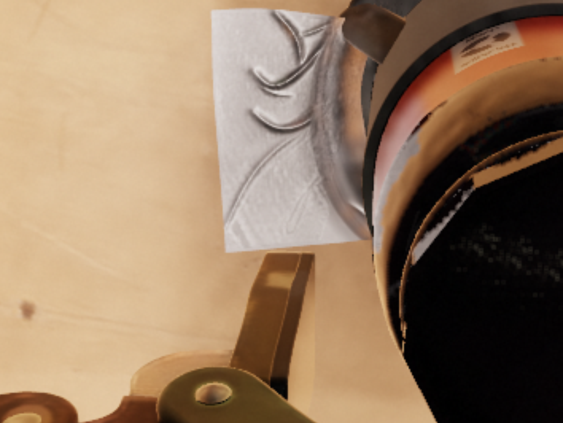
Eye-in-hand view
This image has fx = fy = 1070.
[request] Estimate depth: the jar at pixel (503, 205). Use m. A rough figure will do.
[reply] 0.17 m.
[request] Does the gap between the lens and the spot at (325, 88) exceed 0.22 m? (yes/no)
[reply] Yes.
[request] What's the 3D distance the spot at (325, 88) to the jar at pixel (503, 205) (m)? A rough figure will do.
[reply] 0.13 m.
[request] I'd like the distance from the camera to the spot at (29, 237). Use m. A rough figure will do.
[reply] 0.32 m.
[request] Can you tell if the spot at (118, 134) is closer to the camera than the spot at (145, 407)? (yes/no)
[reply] No.
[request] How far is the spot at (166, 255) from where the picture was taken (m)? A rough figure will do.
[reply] 0.32 m.
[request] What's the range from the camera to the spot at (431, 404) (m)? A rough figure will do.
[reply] 0.17 m.
